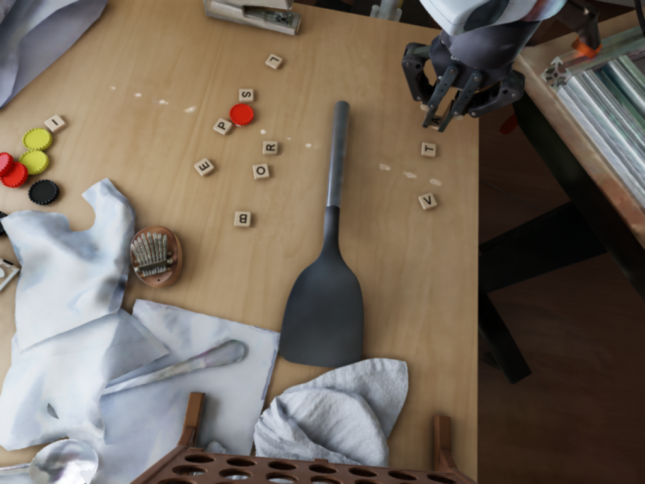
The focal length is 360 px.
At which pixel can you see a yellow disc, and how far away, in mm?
(34, 137), 439 mm

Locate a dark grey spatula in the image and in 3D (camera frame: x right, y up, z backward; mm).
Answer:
[312,336], at (-11, -103, -388)

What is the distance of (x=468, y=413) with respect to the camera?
389 millimetres

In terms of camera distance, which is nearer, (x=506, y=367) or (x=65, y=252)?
(x=65, y=252)

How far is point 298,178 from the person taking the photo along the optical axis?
1.502 ft

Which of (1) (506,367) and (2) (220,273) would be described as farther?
(1) (506,367)

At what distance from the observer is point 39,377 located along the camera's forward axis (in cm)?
34.8

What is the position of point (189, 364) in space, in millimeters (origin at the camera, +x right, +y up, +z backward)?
(-140, -129, -374)

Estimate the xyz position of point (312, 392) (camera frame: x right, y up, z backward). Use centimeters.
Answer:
(-1.0, -15.2, -35.7)

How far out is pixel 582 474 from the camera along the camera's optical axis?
1062 millimetres

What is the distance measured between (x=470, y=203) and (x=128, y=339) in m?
0.434

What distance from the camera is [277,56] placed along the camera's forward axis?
50.9 centimetres

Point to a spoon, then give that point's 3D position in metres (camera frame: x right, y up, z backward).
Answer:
(227, 350), at (-0.102, -0.116, -0.383)

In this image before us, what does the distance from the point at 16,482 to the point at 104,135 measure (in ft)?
1.250

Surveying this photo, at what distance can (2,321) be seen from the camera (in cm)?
37.7

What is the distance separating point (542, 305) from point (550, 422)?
1.193 ft

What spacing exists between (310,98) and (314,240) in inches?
8.21

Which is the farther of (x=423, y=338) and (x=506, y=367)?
(x=506, y=367)

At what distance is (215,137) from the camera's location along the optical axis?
0.466 meters

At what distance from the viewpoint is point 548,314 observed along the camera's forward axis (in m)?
1.206
